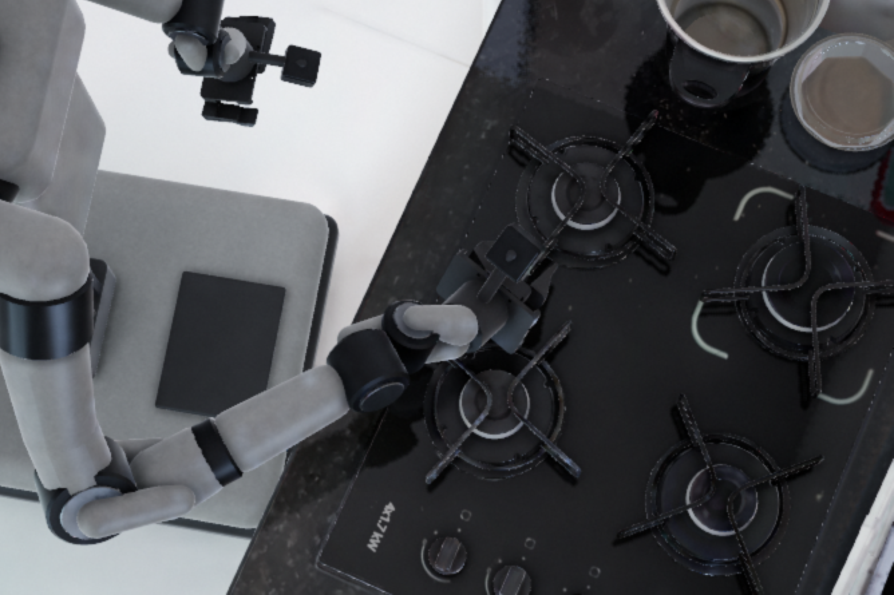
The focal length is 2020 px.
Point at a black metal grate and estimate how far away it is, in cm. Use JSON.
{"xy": [653, 116], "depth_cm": 210.4}
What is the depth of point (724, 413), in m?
2.058
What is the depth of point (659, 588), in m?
2.016
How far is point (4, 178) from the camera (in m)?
1.759
